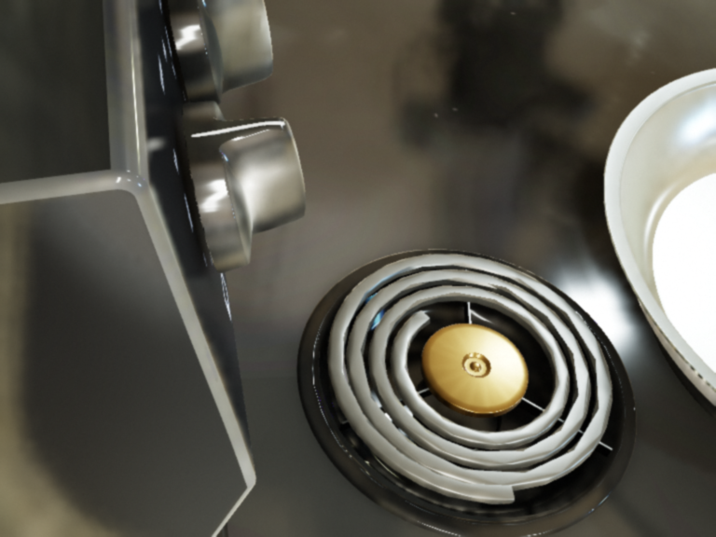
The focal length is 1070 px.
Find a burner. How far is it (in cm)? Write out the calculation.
Location: (472, 365)
Edges: (330, 379), (610, 379)
Span in pixels = 610 - 330 = 280 px
True span ≈ 14.7 cm
Depth = focal length * true span / span in pixels = 1070 * 14.7 / 280 = 56.2 cm
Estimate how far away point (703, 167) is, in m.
0.67
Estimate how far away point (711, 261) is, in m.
0.62
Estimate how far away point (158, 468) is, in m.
0.30
